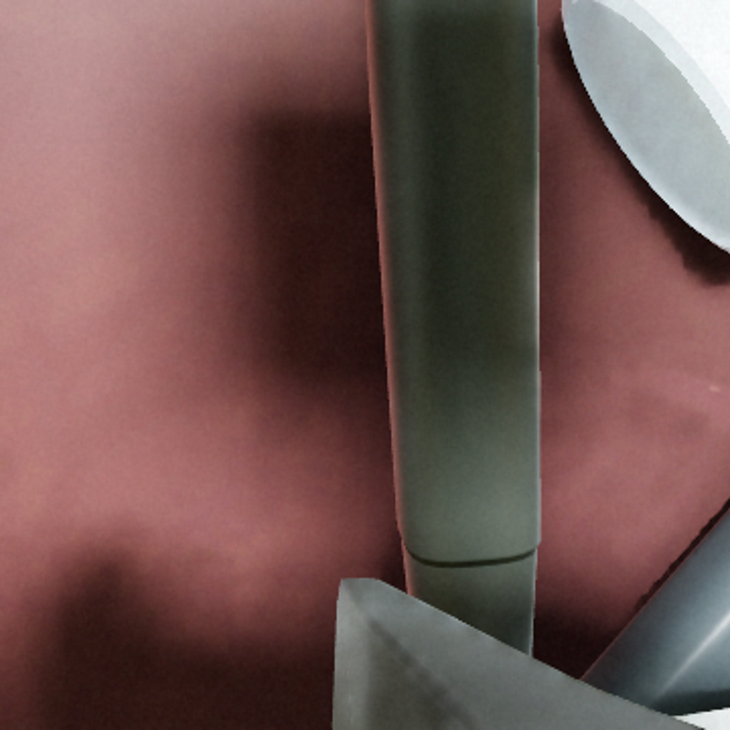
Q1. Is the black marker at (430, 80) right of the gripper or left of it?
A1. right

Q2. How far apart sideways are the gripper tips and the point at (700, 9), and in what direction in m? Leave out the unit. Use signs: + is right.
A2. 0.046

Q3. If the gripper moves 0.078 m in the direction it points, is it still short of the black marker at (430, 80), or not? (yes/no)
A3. no

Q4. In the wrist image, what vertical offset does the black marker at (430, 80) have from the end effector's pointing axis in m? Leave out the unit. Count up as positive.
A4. 0.035

